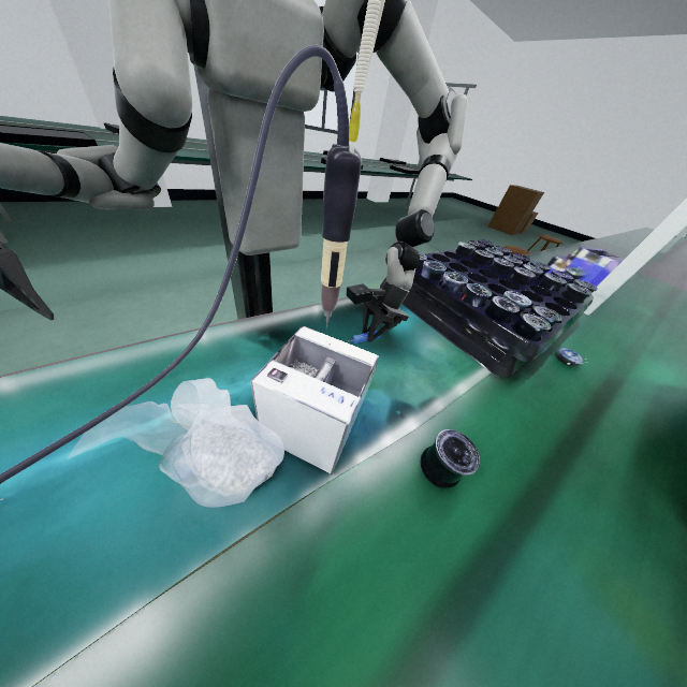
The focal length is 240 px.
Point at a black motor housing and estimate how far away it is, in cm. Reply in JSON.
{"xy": [444, 453], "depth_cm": 38.1}
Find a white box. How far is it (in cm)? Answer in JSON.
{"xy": [316, 426], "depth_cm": 31.8}
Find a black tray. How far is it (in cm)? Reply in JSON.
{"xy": [479, 346], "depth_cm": 66.5}
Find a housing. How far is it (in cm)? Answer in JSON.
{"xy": [527, 327], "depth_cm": 58.8}
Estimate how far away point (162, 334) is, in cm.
155.5
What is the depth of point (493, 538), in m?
0.368
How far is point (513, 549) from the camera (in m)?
0.362
